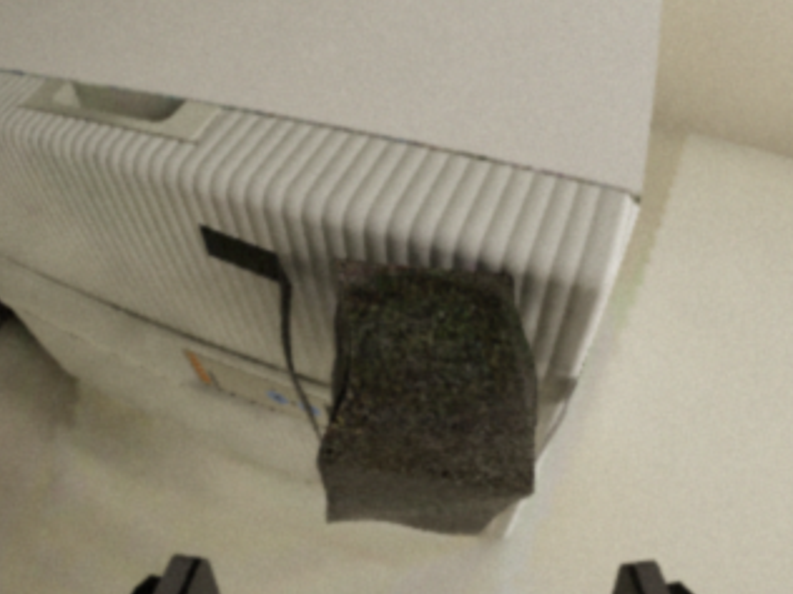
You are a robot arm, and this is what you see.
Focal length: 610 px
Before grasping pixel [372, 209], does the gripper need to go left? -> Yes.
is it lined up with the white boxy appliance near [287, 68] within 2 inches or not -> No.
Which way, up or down in the wrist camera picture, should the jaws move so they point straight at pixel [38, 61]? -> Up.
